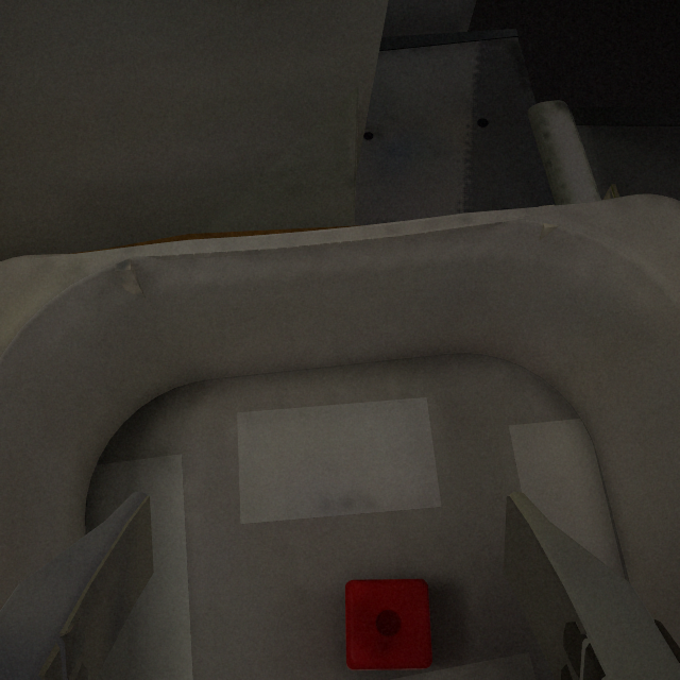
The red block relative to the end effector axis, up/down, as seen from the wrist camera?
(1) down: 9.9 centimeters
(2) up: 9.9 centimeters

1

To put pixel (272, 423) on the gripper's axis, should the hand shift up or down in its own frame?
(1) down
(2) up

1

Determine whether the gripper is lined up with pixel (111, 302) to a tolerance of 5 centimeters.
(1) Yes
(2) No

2

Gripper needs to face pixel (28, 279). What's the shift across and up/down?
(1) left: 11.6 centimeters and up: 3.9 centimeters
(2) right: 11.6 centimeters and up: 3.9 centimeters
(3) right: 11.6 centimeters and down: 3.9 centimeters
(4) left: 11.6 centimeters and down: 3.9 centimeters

1

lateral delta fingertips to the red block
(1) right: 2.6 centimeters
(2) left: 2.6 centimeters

1

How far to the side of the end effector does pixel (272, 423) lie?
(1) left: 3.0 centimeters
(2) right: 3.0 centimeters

1

